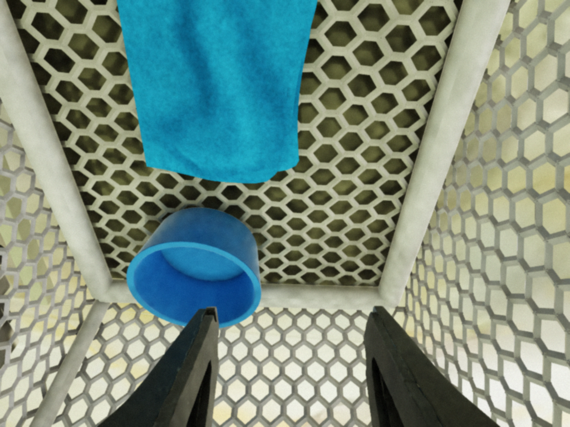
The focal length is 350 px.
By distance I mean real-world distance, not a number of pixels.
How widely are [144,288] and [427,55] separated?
0.303 metres

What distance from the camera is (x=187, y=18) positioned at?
0.220m

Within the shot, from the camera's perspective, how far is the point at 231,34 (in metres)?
0.225

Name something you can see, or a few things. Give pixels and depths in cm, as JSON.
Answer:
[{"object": "blue bowl", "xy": [183, 276], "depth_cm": 36.6}, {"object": "mesh container", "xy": [374, 202], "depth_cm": 31.1}]

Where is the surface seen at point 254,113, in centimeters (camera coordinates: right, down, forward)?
(-2.3, -7.3, 25.8)

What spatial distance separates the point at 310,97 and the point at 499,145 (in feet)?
0.416

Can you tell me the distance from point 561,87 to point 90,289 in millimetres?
413

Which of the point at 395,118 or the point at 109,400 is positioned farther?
the point at 109,400

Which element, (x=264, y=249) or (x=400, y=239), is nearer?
(x=400, y=239)

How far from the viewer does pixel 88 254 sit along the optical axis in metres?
0.336

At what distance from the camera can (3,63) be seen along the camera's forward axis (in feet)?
0.744

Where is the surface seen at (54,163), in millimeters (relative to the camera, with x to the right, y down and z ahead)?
(-180, -39, 277)

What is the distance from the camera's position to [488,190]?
0.751 ft

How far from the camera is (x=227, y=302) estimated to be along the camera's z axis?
0.351 m

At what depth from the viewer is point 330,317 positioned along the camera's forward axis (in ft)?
1.276

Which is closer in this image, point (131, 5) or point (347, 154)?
point (131, 5)

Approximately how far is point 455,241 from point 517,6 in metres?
0.157

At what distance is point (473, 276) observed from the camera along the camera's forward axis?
0.793ft
